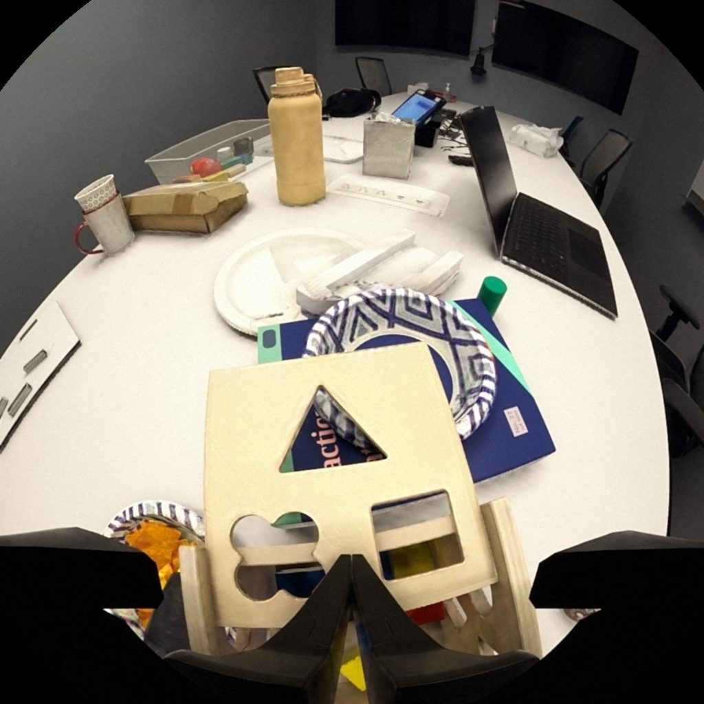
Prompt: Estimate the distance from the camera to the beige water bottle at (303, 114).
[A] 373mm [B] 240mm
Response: A

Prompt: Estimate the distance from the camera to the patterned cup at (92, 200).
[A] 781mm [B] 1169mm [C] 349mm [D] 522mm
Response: C

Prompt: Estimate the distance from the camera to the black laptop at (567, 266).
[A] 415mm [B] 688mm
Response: A

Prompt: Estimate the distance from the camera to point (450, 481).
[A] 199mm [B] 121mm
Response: B

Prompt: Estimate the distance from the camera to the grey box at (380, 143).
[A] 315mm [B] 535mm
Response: B

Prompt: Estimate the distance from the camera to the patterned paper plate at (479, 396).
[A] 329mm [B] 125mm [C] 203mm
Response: C

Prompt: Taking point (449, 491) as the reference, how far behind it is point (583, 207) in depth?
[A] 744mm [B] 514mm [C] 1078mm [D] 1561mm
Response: B

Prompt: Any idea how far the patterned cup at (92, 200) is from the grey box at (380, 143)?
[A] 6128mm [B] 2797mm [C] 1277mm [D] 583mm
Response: D

